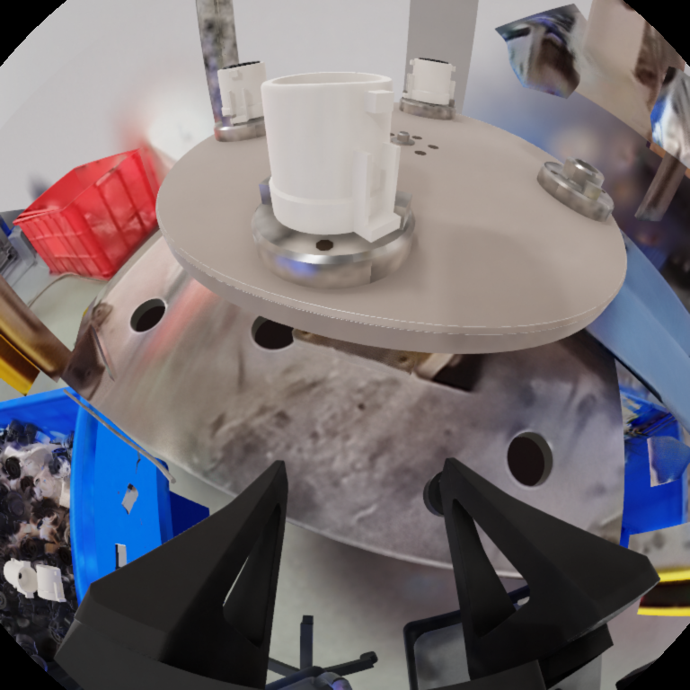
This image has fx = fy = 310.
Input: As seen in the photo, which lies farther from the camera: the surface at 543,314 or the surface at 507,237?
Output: The surface at 507,237
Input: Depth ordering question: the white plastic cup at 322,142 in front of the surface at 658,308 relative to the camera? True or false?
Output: True
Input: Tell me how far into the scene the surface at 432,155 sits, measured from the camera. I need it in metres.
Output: Roughly 0.155 meters
